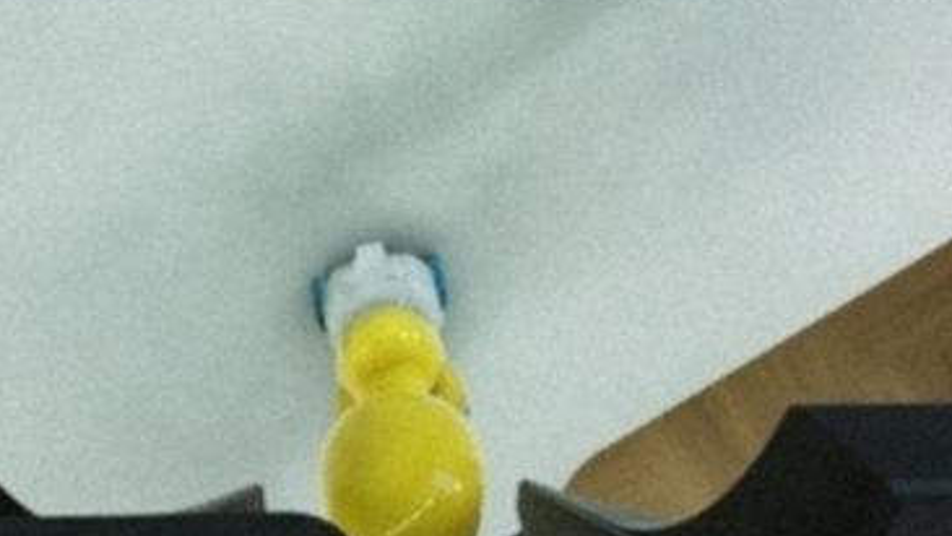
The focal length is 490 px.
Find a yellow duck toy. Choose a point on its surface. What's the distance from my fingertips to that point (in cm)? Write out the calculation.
Where the fingertips would meet: at (391, 496), depth ≈ 14.4 cm
Yellow duck toy: at (420, 469), depth ≈ 13.0 cm
Ahead = object depth - fingertip depth = 13.0 - 14.4 = -1.4 cm
Right of the fingertips ≈ 0.8 cm
Down from the fingertips ≈ -1.5 cm
Distance = √(ahead² + right² + down²) = √((-1.4)² + 0.8² + (-1.5)²) = 2.2 cm
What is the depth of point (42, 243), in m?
0.201
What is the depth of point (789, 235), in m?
0.241
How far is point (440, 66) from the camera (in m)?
0.190
